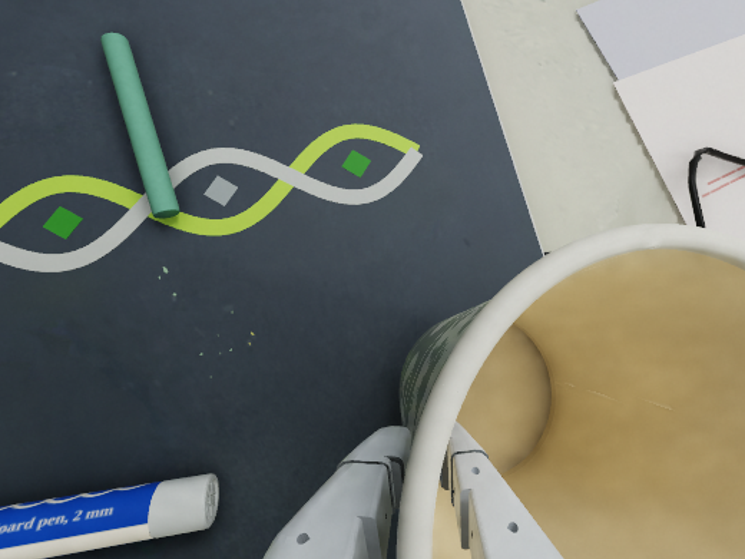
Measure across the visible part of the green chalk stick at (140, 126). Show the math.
True size ≈ 8.2 cm
Opposite edges: (112, 33), (167, 217)
Size in the image = sqrt((167 - 112)^2 + (217 - 33)^2) = 192 px
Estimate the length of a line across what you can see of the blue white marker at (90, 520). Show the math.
True size ≈ 1.8 cm
Opposite edges: (86, 493), (96, 548)
Size in the image = sqrt((96 - 86)^2 + (548 - 493)^2) = 56 px
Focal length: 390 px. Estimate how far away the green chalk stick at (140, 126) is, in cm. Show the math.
Distance = focal length * true size / size in the image = 390 * 8.2 / 192 = 16.7 cm
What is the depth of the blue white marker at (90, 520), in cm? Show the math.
Distance = focal length * true size / size in the image = 390 * 1.8 / 56 = 12.5 cm
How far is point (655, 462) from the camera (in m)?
0.101
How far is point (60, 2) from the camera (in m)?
0.171
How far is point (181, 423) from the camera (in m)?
0.152
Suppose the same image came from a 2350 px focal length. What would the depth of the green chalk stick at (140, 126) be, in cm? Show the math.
Distance = focal length * true size / size in the image = 2350 * 8.2 / 192 = 100.4 cm
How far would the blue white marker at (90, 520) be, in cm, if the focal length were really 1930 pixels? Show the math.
Distance = focal length * true size / size in the image = 1930 * 1.8 / 56 = 62.0 cm
